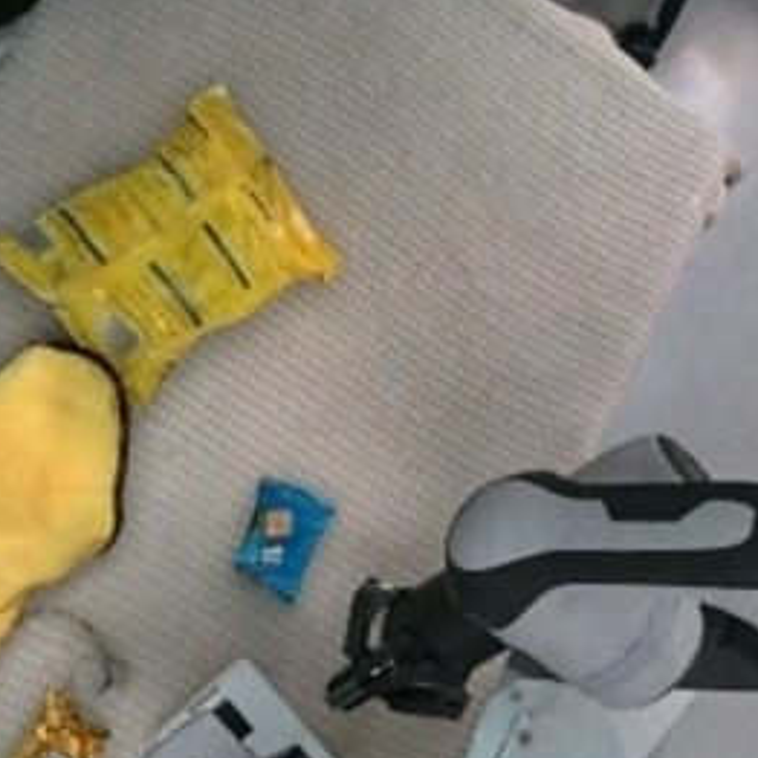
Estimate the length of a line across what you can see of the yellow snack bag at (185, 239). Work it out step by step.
Real span ≈ 21.4 cm
Edge pixels: (65, 323), (279, 176)
Apparent span = √((279 − 65)² + (323 − 176)²) = 260 px
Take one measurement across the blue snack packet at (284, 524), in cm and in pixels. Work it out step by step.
Real span ≈ 8.2 cm
Edge pixels: (260, 579), (301, 489)
Apparent span = √((301 − 260)² + (579 − 489)²) = 99 px
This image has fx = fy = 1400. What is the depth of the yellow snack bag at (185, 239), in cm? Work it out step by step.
Distance = focal length × real span ÷ apparent span = 1400 × 21.4 ÷ 260 = 115.2 cm
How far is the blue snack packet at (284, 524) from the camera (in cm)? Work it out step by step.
Distance = focal length × real span ÷ apparent span = 1400 × 8.2 ÷ 99 = 116.0 cm
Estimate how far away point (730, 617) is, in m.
1.28
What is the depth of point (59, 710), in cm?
105.3
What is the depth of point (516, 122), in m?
1.26
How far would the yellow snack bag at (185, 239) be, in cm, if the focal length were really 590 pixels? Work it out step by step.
Distance = focal length × real span ÷ apparent span = 590 × 21.4 ÷ 260 = 48.6 cm
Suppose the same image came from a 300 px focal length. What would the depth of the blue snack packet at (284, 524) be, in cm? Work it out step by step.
Distance = focal length × real span ÷ apparent span = 300 × 8.2 ÷ 99 = 24.8 cm
